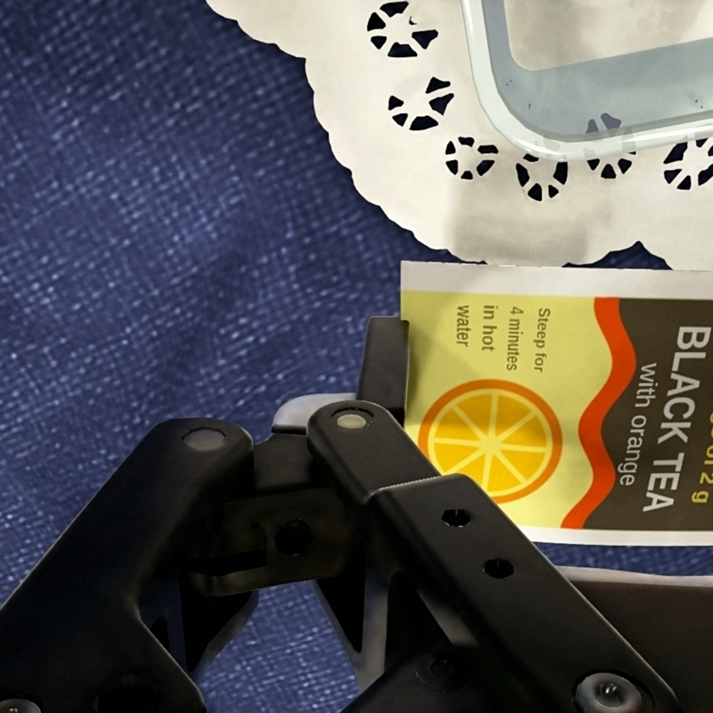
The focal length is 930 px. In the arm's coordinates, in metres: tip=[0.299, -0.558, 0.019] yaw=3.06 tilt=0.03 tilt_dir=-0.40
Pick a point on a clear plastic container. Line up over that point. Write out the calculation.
Clear plastic container: at (628, 116)
Going straight down, the gripper lands at: (546, 270)
Error right in the picture: about 0.007 m
Error up in the picture: about 0.043 m
Picture right, in the arm's axes = (cos(yaw), sin(yaw)) = (cos(3.06), sin(3.06)) = (-0.997, 0.082)
Picture up, in the arm's axes = (-sin(yaw), cos(yaw)) = (-0.082, -0.997)
Move = error right * picture right + error up * picture up = 0.007 * (-0.997, 0.082) + 0.043 * (-0.082, -0.997) = (-0.011, -0.042) m
New position = tip + move = (0.299, -0.558) + (-0.011, -0.042) = (0.288, -0.600) m
Length of the move = sqrt((-0.011)^2 + (-0.042)^2) = 0.043 m
Lined up to begin with (within 0.02 m)? 0.043 >= 0.02, so no
